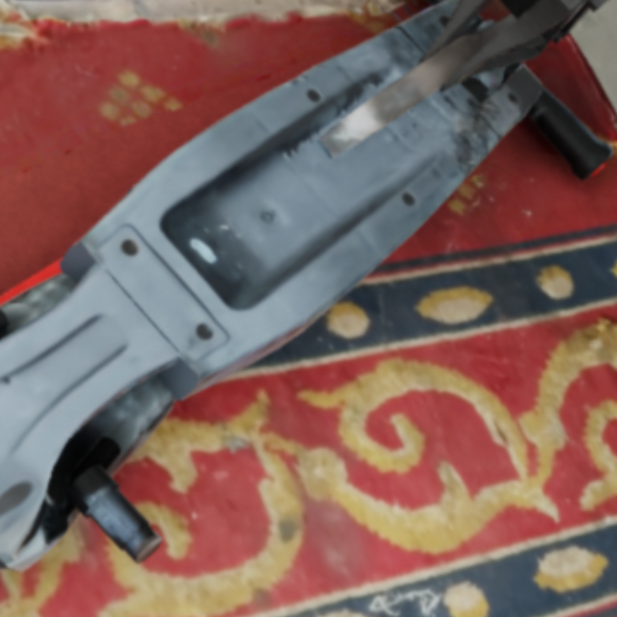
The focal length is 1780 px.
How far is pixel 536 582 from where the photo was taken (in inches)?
48.69

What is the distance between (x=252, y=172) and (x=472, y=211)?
0.259 m

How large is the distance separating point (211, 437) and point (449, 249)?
275mm

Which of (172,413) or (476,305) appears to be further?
(476,305)

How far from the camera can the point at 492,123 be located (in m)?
1.290

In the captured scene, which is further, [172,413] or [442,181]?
[442,181]

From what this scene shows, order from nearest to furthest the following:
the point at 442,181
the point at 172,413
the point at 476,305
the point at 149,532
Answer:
the point at 149,532 → the point at 172,413 → the point at 442,181 → the point at 476,305

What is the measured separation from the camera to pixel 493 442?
1.278 metres

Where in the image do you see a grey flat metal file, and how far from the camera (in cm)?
(403, 94), 120.3 cm

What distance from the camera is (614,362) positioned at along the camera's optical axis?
1.366m

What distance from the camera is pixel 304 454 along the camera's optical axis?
119.6 cm

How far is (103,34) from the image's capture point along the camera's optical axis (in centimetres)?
128.4

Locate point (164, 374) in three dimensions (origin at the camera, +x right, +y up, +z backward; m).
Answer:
(-0.088, -0.040, -1.091)

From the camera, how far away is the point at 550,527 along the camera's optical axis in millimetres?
1269

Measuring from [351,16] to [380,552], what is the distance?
45.3cm

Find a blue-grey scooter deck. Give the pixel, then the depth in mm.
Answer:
(226, 265), 1127 mm

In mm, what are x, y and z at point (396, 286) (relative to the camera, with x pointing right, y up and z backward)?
(64, 16, -1301)

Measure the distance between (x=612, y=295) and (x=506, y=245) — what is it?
0.322 ft

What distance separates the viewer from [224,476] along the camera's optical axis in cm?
116.0
